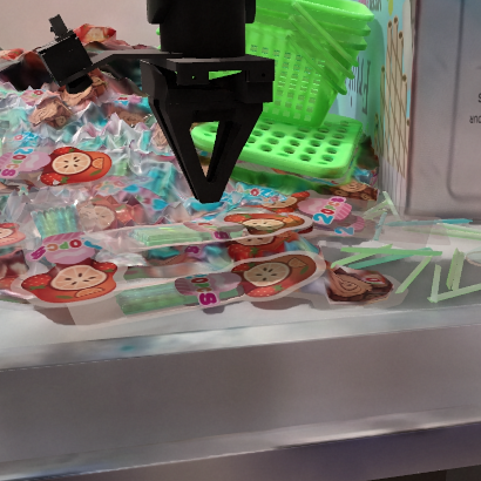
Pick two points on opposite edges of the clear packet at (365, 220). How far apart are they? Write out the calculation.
True span ≈ 13.6 cm
Edge pixels: (267, 202), (430, 232)
Apparent span = √((430 - 267)² + (232 - 202)²) = 166 px
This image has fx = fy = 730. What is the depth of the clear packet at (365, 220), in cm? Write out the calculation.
Distance = focal length × true span / apparent span = 730 × 13.6 / 166 = 59.8 cm
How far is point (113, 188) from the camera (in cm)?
58.7
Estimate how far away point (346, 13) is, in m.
0.684
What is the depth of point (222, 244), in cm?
52.8
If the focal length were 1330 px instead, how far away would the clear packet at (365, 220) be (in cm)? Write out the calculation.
Distance = focal length × true span / apparent span = 1330 × 13.6 / 166 = 109.0 cm
